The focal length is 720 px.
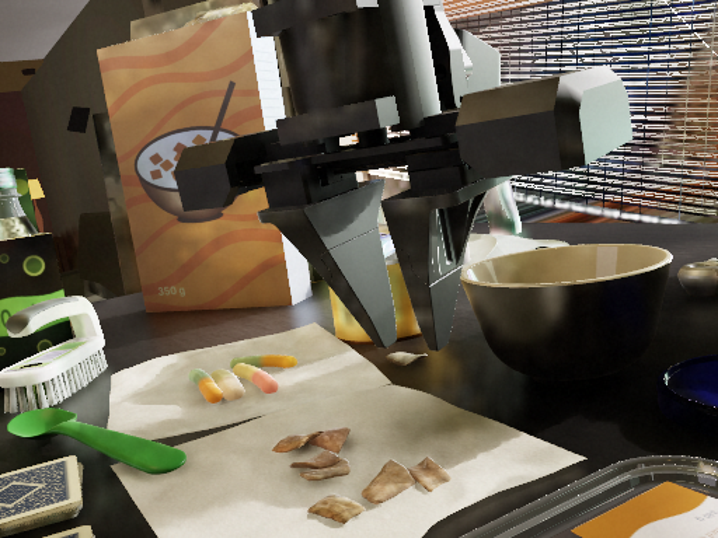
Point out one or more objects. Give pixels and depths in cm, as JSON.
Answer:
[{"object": "green spoon", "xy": [46, 425], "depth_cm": 44.0}]

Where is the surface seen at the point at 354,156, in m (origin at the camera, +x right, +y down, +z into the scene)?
(-0.002, -0.043, 0.278)

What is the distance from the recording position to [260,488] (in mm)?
315

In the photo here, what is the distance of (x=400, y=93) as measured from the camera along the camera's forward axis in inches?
10.34

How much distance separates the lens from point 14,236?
0.557 m

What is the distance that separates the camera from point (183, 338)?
65.6 centimetres

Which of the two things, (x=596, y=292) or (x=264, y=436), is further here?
(x=264, y=436)

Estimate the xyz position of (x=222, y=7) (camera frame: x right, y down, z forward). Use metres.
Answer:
(-0.141, -0.269, 0.745)

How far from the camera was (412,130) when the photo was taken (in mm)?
274

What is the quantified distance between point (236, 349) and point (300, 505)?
269mm

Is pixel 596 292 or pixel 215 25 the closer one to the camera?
pixel 596 292

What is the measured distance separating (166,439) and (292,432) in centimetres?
7.7

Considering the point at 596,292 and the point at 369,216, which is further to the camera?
the point at 596,292

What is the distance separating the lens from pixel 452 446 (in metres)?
0.330

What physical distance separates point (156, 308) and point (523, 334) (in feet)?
1.763

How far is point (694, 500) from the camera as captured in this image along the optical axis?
254 mm

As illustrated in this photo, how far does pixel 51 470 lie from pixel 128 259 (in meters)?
1.113

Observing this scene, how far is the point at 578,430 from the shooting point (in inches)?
13.17
